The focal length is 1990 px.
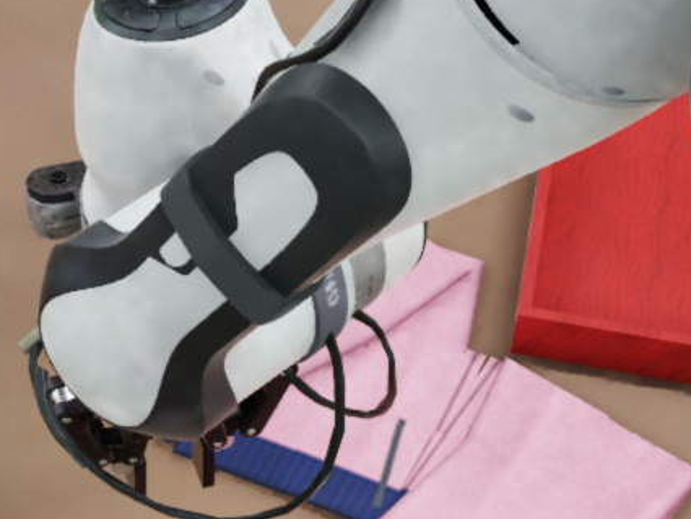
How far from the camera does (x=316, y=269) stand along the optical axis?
70.6 centimetres

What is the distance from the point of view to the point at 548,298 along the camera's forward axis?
4.391ft

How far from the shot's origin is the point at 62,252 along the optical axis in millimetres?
819

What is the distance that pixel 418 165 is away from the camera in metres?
0.67

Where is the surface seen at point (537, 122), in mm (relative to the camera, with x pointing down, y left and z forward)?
(-45, -63, 653)

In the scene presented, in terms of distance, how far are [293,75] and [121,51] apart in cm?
19.2

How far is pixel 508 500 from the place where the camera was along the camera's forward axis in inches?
48.00

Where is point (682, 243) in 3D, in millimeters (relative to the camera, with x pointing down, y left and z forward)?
(-11, -232, 1380)

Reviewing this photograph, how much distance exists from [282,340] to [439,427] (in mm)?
445

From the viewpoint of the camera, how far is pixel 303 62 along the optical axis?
2.227ft

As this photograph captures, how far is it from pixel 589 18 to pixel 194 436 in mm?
300

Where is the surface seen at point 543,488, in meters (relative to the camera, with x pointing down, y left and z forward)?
(0.141, -0.122, 1.229)

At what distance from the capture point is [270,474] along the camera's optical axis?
122.8 cm

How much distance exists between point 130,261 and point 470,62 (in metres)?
0.19

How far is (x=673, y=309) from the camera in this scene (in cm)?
133.9

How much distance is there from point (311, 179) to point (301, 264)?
0.131 feet

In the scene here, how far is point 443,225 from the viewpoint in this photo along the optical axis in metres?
1.38

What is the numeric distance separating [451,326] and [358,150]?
661 millimetres
